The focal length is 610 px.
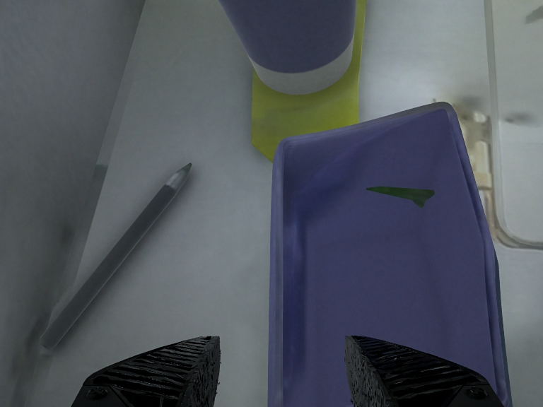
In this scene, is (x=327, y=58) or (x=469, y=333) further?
(x=327, y=58)

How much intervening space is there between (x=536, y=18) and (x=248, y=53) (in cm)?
18.1

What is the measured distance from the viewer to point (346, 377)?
289 mm

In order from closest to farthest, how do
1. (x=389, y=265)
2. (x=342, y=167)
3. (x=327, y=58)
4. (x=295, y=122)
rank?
(x=342, y=167)
(x=389, y=265)
(x=327, y=58)
(x=295, y=122)

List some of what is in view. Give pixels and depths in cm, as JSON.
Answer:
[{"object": "thin grey pen", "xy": [47, 338], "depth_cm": 31.7}]

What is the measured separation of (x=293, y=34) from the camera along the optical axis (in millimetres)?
316

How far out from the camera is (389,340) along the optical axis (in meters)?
0.295

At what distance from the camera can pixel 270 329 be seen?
0.224m

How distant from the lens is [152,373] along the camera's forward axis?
5.97 inches

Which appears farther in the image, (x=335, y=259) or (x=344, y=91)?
(x=344, y=91)

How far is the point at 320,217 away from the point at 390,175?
40 millimetres

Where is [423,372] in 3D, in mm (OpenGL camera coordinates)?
(38, -42, -153)

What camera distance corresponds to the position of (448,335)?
0.948 feet

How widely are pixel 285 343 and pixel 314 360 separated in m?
0.039

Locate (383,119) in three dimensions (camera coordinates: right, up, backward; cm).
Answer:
(4.4, 3.4, -24.3)

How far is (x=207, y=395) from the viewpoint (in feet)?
0.545

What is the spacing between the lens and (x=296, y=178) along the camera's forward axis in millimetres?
291

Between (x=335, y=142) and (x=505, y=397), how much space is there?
0.396ft
